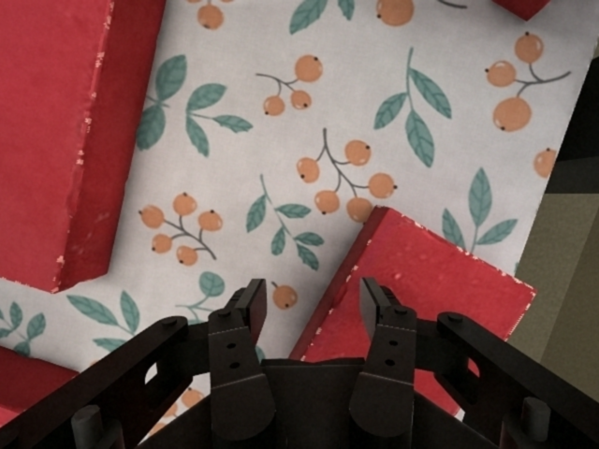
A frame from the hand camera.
Prompt: depth of the spot at pixel column 183, row 40
(Unit: mm)
Response: 224 mm

Prompt: Farther one, the spot at pixel column 284, row 384 or the spot at pixel column 196, row 383?
Response: the spot at pixel column 196, row 383

Prompt: What's the as-the-crow-flies distance from the spot at pixel column 543, row 417 to the spot at pixel column 284, row 384, in mm?
Response: 60 mm

Prompt: Answer this for the image: the spot at pixel column 253, row 276 closer to the camera than the spot at pixel column 543, row 417? (Y/N)
Response: N

Prompt: depth of the spot at pixel column 0, row 402
(Unit: mm)
Response: 217 mm

Prompt: how far is it the spot at pixel column 0, row 402 to the spot at pixel column 183, row 40
(Unit: mm)
Response: 301 mm

Prompt: Would the spot at pixel column 537, row 17 be more than 100 mm from the camera in this shot? (Y/N)
Response: Y

